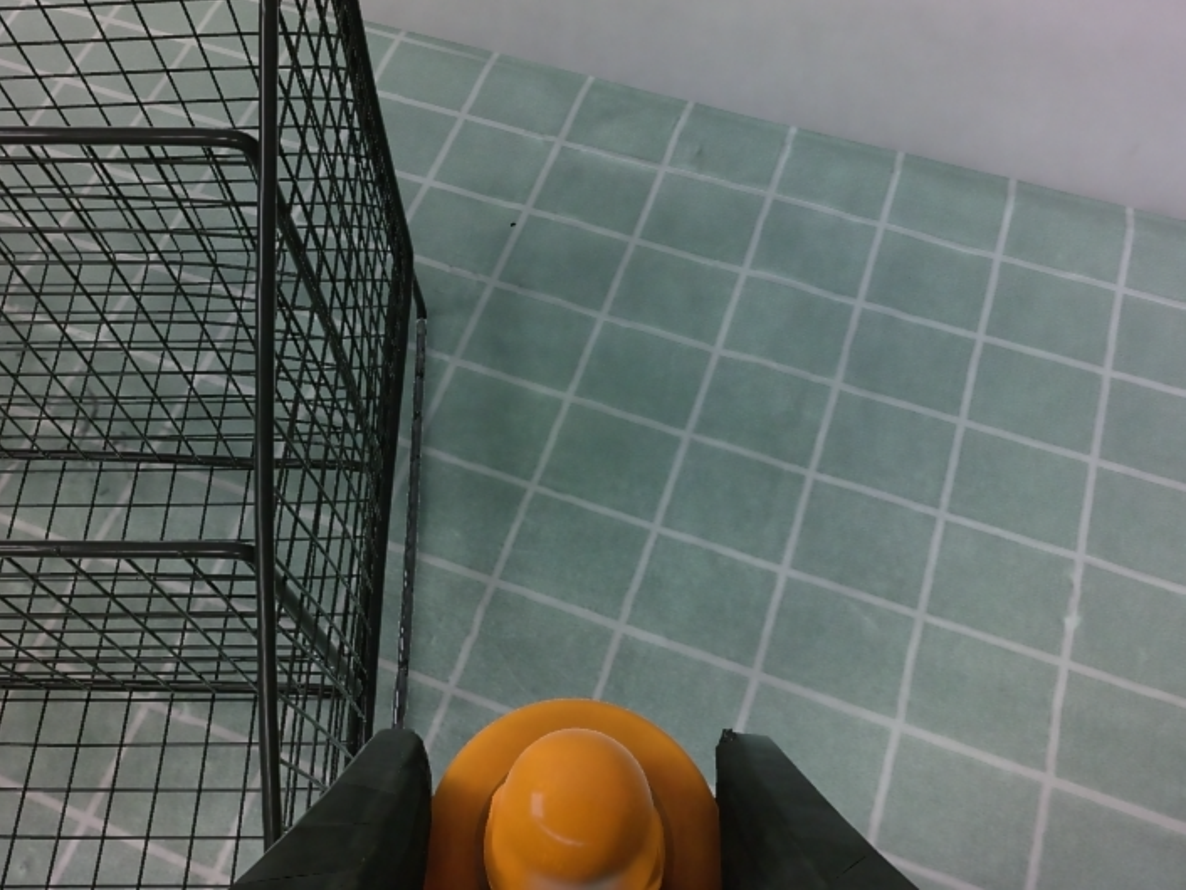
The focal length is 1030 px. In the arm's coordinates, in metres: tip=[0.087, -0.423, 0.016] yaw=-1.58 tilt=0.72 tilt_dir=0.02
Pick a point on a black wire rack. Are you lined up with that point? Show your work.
Black wire rack: at (367, 643)
Where the gripper would land if lowered vertically: (572, 809)
Error right in the image ≈ -0.064 m
Error up in the image ≈ 0.064 m
Image right, in the arm's axes = (cos(yaw), sin(yaw)) = (cos(-1.58), sin(-1.58)) = (-0.009, -1.000)
Image up, in the arm's axes = (-sin(yaw), cos(yaw)) = (1.000, -0.009)
Move = error right * image right + error up * image up = -0.064 * (-0.009, -1.000) + 0.064 * (1.000, -0.009) = (0.065, 0.063) m
New position = tip + move = (0.087, -0.423) + (0.065, 0.063) = (0.152, -0.360) m
Distance to move = sqrt(0.065^2 + 0.063^2) = 0.091 m
Lined up (within 0.02 m)? 0.091 >= 0.02, so no
